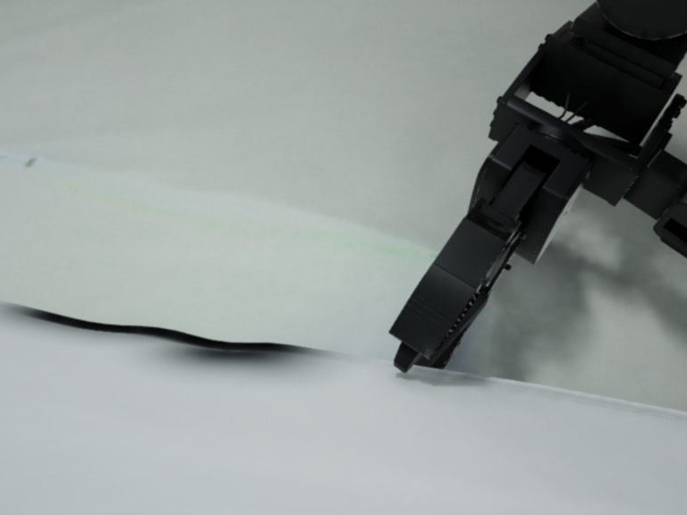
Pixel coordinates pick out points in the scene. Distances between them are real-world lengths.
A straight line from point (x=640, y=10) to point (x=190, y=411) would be 32.2cm long.
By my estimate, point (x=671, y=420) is 31.5cm from the camera.
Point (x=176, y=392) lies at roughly 27.3cm from the camera.
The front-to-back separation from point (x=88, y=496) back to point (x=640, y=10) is 13.7cm.
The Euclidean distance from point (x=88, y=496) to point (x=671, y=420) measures 27.4cm.
